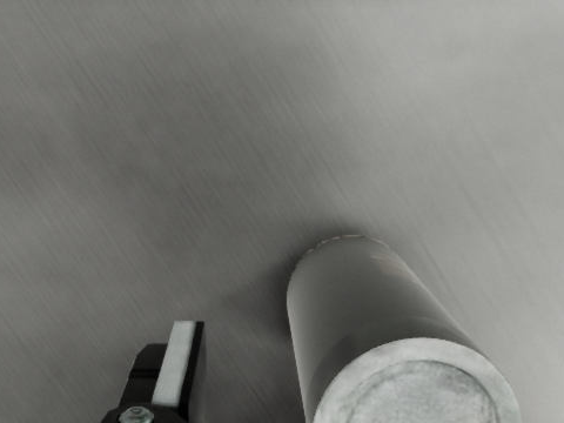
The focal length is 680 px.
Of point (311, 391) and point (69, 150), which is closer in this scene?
point (311, 391)

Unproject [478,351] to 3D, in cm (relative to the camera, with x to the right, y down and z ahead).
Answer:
(3.8, 2.7, 13.1)

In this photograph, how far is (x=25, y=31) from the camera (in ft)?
0.664

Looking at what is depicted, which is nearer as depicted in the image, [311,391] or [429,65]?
[311,391]

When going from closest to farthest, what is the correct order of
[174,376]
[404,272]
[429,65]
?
1. [174,376]
2. [404,272]
3. [429,65]

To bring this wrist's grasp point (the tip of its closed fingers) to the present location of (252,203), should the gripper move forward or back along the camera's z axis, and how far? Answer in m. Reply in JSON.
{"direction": "forward", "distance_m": 0.046}

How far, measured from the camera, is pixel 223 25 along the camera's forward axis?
204mm

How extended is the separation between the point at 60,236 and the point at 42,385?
0.051 meters

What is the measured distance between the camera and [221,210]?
0.215 meters

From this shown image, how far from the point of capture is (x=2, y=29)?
20.2 cm

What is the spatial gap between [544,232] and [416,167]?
47 mm

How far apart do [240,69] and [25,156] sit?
72mm

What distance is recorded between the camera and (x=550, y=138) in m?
0.215

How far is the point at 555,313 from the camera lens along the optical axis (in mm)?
225

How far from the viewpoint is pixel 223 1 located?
20.3 cm

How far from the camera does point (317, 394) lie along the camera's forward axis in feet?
0.436

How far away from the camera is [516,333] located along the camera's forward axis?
0.226m

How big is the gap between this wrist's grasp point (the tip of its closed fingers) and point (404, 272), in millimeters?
20

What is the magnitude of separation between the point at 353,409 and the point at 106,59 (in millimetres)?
130

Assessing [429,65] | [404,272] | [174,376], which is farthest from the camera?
[429,65]

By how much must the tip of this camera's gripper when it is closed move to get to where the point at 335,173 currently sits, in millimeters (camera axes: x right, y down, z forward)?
(-9, -42, 45)

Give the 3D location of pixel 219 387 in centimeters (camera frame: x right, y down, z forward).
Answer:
(-2.1, 5.8, 22.6)

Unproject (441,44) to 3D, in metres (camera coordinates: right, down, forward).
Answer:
(0.048, -0.051, 0.208)

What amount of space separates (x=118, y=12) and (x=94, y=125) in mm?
35

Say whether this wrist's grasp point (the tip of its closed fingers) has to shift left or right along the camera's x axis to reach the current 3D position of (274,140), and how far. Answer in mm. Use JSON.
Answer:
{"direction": "left", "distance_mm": 28}

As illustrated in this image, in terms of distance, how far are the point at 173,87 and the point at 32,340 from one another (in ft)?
0.308
